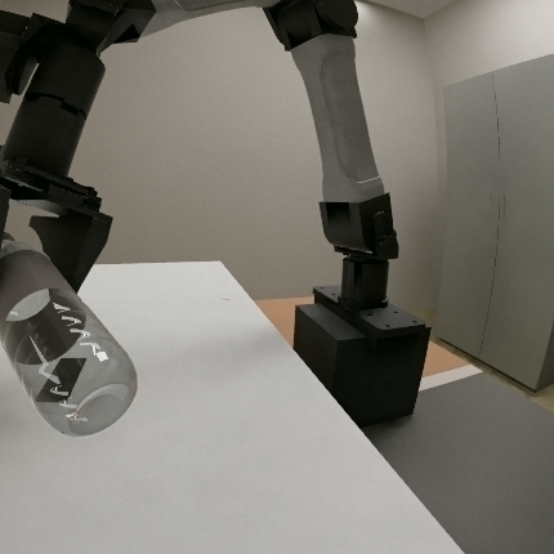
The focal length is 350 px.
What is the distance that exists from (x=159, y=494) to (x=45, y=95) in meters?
0.270

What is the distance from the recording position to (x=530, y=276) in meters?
1.488

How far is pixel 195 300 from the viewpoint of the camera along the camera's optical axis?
51.9cm

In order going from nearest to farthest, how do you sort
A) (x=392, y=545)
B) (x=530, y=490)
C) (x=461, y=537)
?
(x=392, y=545), (x=461, y=537), (x=530, y=490)

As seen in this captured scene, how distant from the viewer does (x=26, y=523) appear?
0.361ft

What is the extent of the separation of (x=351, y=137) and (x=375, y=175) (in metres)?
0.056

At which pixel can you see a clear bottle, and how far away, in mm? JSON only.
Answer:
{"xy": [86, 389], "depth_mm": 129}

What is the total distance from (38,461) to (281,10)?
0.501 metres

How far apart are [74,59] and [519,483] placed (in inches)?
23.44

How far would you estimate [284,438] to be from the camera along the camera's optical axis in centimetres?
21.5

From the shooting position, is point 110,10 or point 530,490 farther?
point 530,490

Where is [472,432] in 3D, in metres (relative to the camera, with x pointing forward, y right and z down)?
(0.400, 0.273, 0.211)

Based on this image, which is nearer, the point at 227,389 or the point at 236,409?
the point at 236,409

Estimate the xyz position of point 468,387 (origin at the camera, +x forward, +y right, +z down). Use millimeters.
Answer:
(519, 330, 187)

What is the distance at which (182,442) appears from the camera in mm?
203

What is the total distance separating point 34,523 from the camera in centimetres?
11.2

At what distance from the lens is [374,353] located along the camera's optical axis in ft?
1.327

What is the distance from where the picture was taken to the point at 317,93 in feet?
1.179
